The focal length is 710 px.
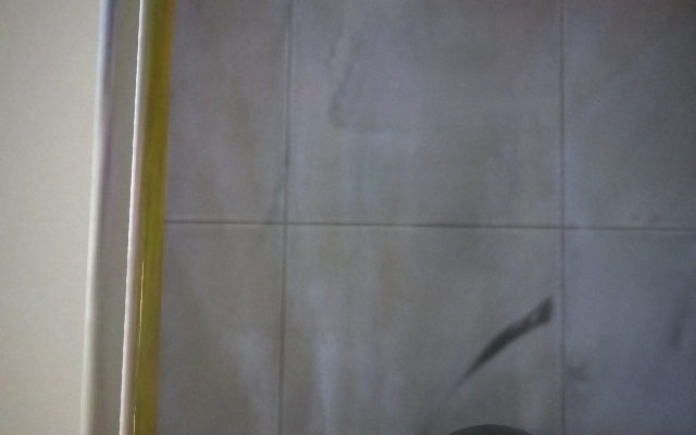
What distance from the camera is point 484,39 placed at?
285 mm

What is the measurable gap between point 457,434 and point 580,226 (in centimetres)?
9.3

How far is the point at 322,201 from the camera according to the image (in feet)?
0.930

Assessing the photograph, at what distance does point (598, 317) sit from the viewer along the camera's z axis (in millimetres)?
274

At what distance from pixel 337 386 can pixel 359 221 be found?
65 mm

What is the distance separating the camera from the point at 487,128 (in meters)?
0.282

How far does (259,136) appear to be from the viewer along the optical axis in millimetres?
287

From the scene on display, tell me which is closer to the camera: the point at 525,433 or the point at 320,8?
the point at 525,433

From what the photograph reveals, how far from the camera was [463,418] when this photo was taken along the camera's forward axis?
274 millimetres

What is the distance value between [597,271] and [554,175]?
41mm

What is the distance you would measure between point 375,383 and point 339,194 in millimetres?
76

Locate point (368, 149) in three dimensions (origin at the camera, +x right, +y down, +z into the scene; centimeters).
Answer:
(0.8, -2.7, 28.4)

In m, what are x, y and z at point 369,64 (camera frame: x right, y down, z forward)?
(0.009, -0.062, 0.287)

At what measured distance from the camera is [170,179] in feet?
0.944

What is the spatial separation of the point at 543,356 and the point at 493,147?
0.275 feet

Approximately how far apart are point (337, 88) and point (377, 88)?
1.6 centimetres

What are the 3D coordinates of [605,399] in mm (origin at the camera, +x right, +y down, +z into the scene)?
(99, 70, 271)

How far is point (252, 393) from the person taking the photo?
27.9 cm

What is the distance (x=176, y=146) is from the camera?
28.9 cm
